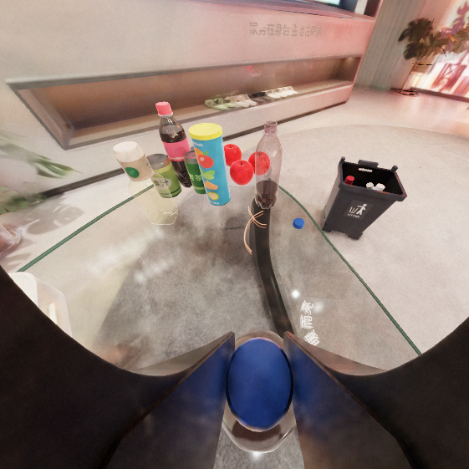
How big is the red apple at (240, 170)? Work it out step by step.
Actual span ≈ 7.5 cm
Endpoints: (232, 163), (250, 180)
Span in pixels = √((250 - 232)² + (180 - 163)²) = 25 px
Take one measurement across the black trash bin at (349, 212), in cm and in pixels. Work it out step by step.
Actual span ≈ 37.7 cm
Endpoints: (355, 238), (376, 162)
Span in pixels = √((376 - 355)² + (238 - 162)²) = 79 px
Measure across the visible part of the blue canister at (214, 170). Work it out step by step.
Actual span ≈ 6.4 cm
Endpoints: (200, 172), (226, 169)
Span in pixels = √((226 - 200)² + (172 - 169)²) = 26 px
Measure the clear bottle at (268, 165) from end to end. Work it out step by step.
Actual span ≈ 20.9 cm
Endpoints: (268, 120), (268, 208)
Span in pixels = 208 - 120 = 88 px
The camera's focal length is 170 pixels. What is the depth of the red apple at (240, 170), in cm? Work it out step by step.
Distance = focal length × actual span / span in pixels = 170 × 7.5 / 25 = 51.0 cm
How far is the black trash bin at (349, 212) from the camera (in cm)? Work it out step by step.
Distance = focal length × actual span / span in pixels = 170 × 37.7 / 79 = 81.1 cm
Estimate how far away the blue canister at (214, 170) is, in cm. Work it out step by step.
Distance = focal length × actual span / span in pixels = 170 × 6.4 / 26 = 41.8 cm
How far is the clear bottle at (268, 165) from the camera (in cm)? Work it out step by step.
Distance = focal length × actual span / span in pixels = 170 × 20.9 / 88 = 40.4 cm
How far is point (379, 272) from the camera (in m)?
0.774
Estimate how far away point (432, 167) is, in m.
1.399
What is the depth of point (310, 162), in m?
1.423
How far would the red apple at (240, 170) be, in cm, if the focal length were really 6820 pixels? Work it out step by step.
Distance = focal length × actual span / span in pixels = 6820 × 7.5 / 25 = 2046.0 cm
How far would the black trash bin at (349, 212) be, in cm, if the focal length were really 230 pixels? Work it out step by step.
Distance = focal length × actual span / span in pixels = 230 × 37.7 / 79 = 109.8 cm
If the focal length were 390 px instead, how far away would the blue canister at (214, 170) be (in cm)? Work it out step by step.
Distance = focal length × actual span / span in pixels = 390 × 6.4 / 26 = 96.0 cm
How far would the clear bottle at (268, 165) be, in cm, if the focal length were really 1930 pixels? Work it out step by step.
Distance = focal length × actual span / span in pixels = 1930 × 20.9 / 88 = 458.4 cm
